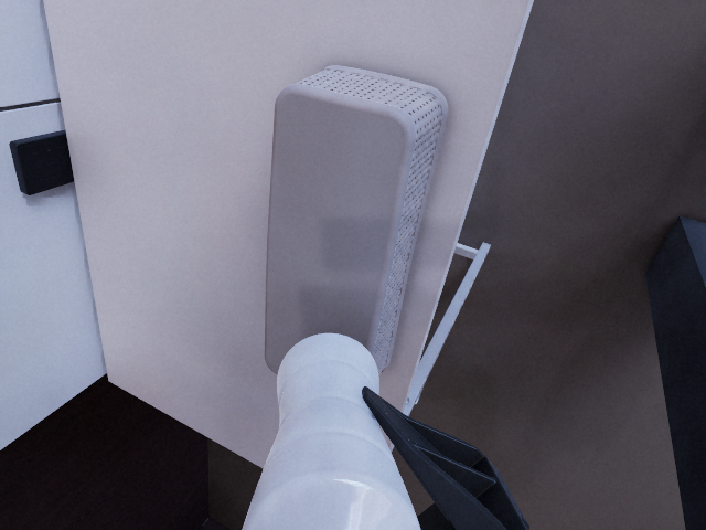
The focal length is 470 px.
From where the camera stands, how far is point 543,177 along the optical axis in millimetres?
1016

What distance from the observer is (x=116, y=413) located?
4.773ft

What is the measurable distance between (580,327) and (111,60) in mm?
1095

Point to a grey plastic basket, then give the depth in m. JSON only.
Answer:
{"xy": [331, 157], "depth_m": 0.281}

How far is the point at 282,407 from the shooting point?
252 millimetres

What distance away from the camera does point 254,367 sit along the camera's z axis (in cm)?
50.1

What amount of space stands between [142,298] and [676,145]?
96.1 centimetres

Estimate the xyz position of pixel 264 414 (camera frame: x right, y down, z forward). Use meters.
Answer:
(-0.100, 0.169, 0.531)

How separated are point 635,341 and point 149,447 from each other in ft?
5.215

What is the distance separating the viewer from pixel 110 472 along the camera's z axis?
153.5 cm

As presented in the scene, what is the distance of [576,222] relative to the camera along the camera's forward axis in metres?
1.027

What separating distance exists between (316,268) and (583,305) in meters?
0.965

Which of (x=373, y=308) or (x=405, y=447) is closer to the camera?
(x=405, y=447)

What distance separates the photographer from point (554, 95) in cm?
94.1

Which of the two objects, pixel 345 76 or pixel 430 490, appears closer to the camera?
pixel 430 490

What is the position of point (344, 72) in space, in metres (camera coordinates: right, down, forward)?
(-0.005, -0.125, 0.306)

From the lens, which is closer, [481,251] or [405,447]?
[405,447]

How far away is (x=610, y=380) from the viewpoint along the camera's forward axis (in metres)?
1.153
